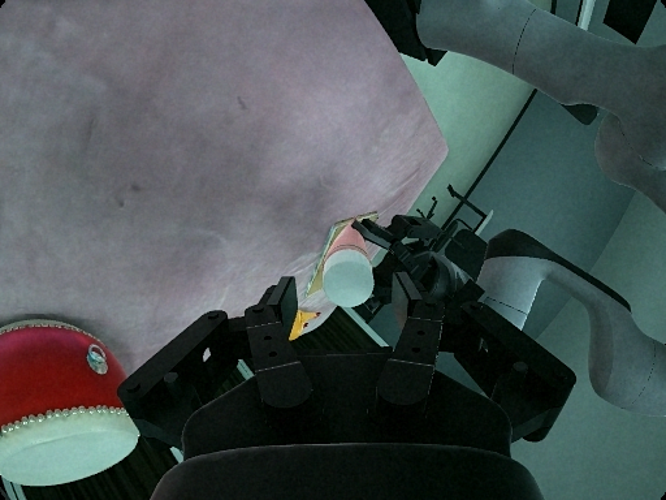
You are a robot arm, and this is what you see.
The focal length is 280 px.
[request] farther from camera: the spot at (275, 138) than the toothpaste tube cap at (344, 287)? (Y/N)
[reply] Y
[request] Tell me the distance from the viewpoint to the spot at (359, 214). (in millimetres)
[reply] 581 mm
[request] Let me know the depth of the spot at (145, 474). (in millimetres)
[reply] 505 mm
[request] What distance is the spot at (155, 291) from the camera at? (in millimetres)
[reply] 305 mm
